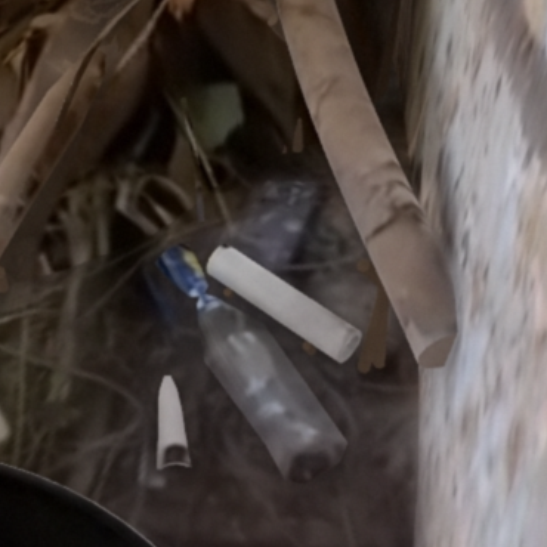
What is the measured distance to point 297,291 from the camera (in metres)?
0.47

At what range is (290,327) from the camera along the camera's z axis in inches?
18.19

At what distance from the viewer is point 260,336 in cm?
46.1

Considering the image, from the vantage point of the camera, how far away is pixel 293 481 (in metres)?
0.43

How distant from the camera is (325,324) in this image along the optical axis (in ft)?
1.48

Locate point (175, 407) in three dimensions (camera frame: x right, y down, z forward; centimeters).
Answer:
(-4.5, 6.2, 45.0)

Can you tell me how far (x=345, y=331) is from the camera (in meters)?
0.45

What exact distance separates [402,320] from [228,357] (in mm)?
94

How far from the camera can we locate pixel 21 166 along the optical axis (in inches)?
18.48

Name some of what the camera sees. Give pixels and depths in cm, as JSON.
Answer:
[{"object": "dry wooden branch", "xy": [411, 294], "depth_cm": 39.5}, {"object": "clear bottle", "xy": [280, 389], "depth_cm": 44.7}]

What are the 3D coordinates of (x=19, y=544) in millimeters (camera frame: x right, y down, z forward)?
(-62, 66, 233)

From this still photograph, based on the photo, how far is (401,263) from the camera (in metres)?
0.40
